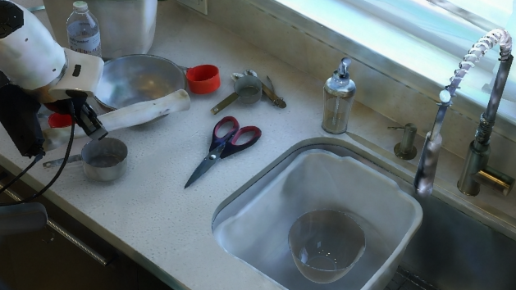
the whitish rolling pin at pixel (120,117) or the glass soap bottle at pixel (342,103) nearer to camera
Answer:
The whitish rolling pin.
